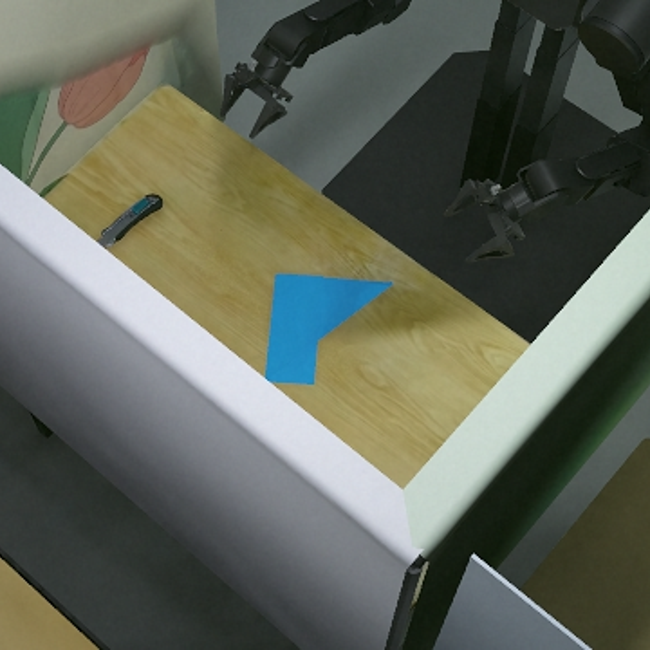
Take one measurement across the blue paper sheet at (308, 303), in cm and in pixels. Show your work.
Physical size ≈ 13.2 cm
Edge pixels: (286, 274), (329, 331)
Size in the image = √((329 − 286)² + (331 − 274)²) = 71 px
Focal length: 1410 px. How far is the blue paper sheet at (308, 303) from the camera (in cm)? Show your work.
Depth = focal length × physical size / size in the image = 1410 × 13.2 / 71 = 262.1 cm
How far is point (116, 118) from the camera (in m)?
2.619
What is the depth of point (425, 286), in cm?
247.3
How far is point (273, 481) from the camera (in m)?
1.554
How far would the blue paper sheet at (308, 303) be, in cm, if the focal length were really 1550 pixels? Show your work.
Depth = focal length × physical size / size in the image = 1550 × 13.2 / 71 = 288.2 cm
